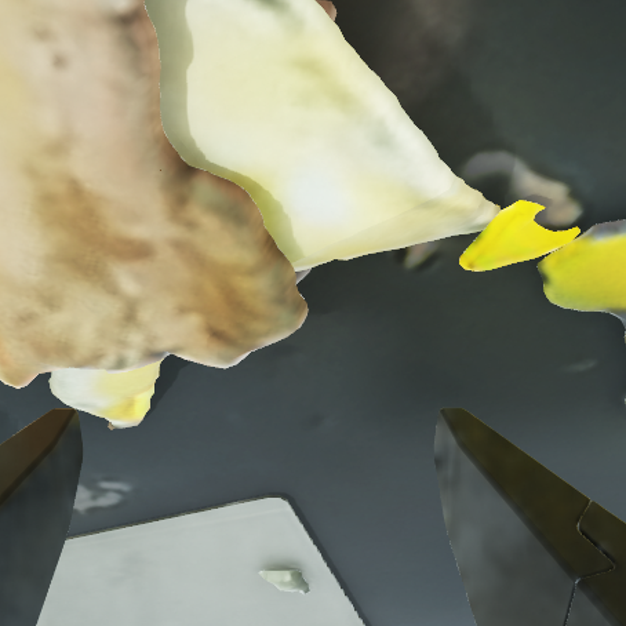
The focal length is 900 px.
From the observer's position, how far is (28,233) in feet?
0.486

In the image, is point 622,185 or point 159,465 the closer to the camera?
point 622,185

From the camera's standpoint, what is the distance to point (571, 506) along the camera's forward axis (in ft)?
0.376

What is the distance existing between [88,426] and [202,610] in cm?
10.3

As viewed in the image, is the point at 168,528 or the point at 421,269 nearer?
the point at 421,269

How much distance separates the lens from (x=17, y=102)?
0.129 meters

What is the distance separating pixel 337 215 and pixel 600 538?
0.244ft

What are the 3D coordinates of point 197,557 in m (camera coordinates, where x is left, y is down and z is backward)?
(0.035, 0.075, -0.278)

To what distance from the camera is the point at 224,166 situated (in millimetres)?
149

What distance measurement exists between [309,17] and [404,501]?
0.167m

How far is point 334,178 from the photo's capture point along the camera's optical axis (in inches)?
6.05

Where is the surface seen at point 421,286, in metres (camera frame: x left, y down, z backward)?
(-0.024, -0.006, -0.199)

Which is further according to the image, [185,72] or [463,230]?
[463,230]

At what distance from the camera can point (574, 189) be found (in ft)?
0.594

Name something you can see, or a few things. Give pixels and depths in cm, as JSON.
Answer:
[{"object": "grey metal spatula", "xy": [173, 583], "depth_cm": 29.0}]

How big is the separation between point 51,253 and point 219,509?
127 mm

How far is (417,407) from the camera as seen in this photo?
0.231 meters

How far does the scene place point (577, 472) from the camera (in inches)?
10.12
